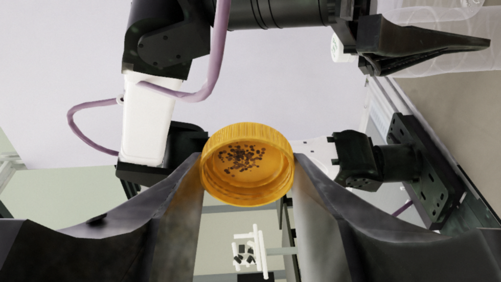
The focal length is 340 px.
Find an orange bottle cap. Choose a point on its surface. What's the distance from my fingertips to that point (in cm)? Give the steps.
Where the fingertips would meet: at (248, 151), depth ≈ 14.3 cm
Orange bottle cap: at (238, 172), depth ≈ 15.5 cm
Forward = object depth - fingertip depth = 15.5 - 14.3 = 1.2 cm
Right of the fingertips ≈ -0.5 cm
Down from the fingertips ≈ 1.0 cm
Total distance = sqrt(forward^2 + right^2 + down^2) = sqrt(1.2^2 + (-0.5)^2 + 1.0^2) = 1.6 cm
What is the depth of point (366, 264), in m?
0.068
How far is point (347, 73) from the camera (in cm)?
80.7
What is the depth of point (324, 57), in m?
0.776
